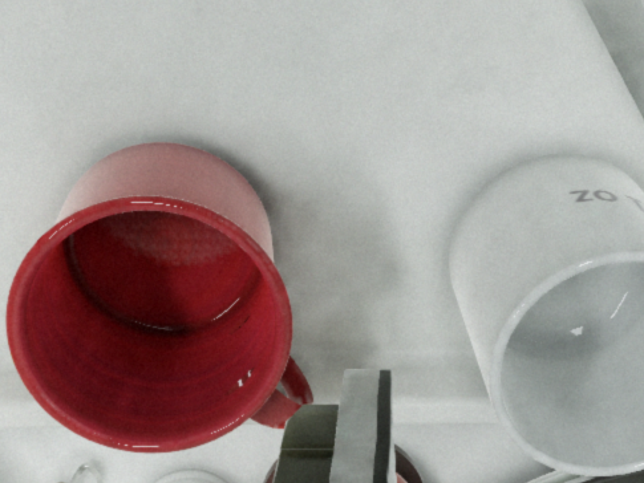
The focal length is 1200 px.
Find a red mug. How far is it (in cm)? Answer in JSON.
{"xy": [199, 332], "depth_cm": 47.0}
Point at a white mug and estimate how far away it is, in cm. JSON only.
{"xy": [558, 251], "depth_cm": 37.4}
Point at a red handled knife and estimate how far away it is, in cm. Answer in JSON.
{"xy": [632, 31], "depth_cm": 42.1}
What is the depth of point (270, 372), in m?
0.40
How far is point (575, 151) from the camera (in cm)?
44.6
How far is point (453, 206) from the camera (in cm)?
45.4
